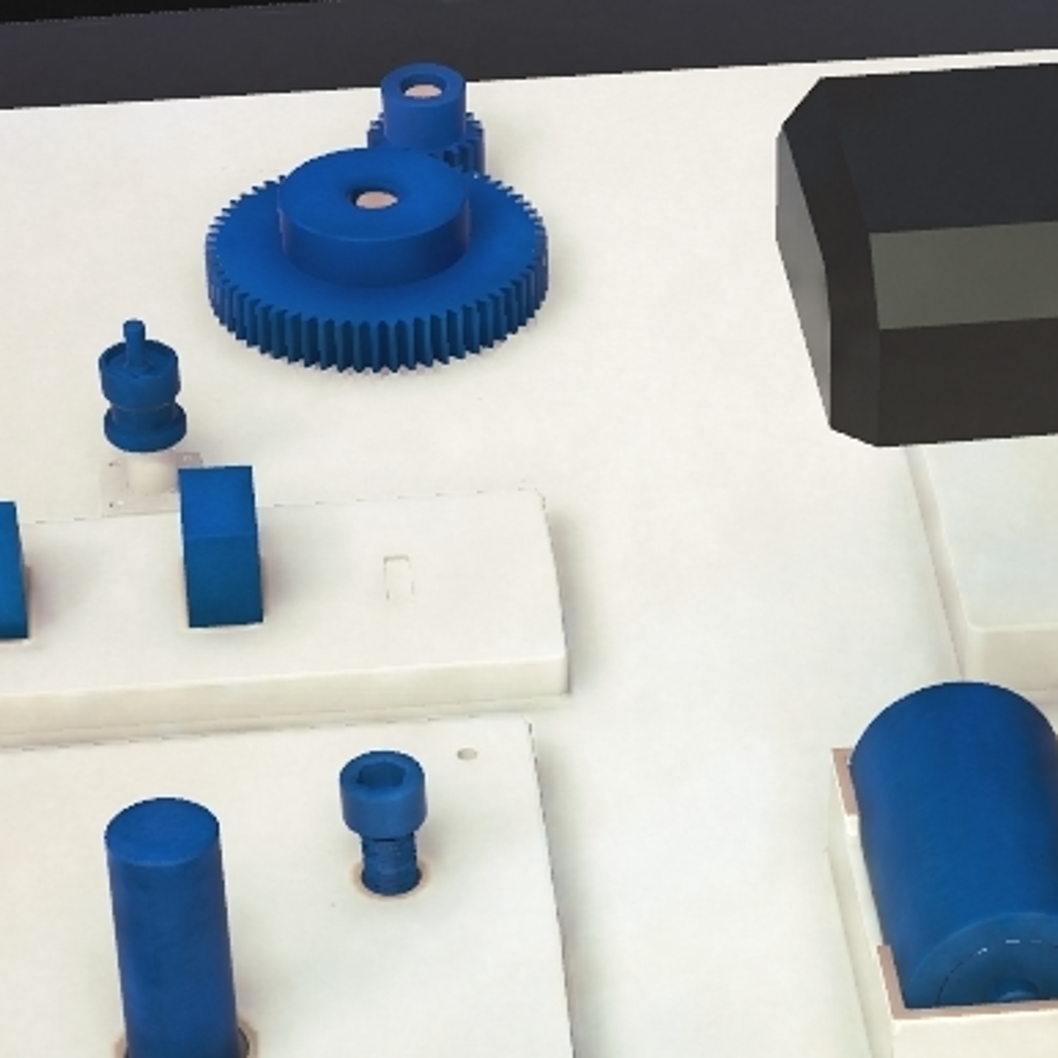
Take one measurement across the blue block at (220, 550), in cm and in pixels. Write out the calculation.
Real size ≈ 2.7 cm
Edges: (215, 466), (226, 624)
Apparent size = √((226 - 215)² + (624 - 466)²) = 158 px
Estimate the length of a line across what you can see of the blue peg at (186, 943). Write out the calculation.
Real size ≈ 1.6 cm
Edges: (117, 951), (229, 939)
Apparent size = √((229 - 117)² + (951 - 939)²) = 113 px
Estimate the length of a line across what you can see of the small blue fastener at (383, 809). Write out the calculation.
Real size ≈ 2.3 cm
Edges: (383, 751), (383, 896)
Apparent size = 896 - 751 = 145 px
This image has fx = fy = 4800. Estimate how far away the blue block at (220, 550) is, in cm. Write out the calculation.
Distance = focal length × real size / apparent size = 4800 × 2.7 / 158 = 82.0 cm
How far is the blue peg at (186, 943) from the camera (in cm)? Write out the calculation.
Distance = focal length × real size / apparent size = 4800 × 1.6 / 113 = 68.0 cm
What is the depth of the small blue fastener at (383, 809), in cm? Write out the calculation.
Distance = focal length × real size / apparent size = 4800 × 2.3 / 145 = 76.1 cm
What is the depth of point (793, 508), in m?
0.821
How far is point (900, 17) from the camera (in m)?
0.981
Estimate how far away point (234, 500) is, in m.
0.775
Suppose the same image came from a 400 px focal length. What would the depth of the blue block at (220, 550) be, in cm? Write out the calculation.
Distance = focal length × real size / apparent size = 400 × 2.7 / 158 = 6.8 cm
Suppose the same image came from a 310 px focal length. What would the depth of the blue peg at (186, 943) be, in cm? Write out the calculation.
Distance = focal length × real size / apparent size = 310 × 1.6 / 113 = 4.4 cm
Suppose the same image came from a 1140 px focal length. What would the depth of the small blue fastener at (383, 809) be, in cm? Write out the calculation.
Distance = focal length × real size / apparent size = 1140 × 2.3 / 145 = 18.1 cm
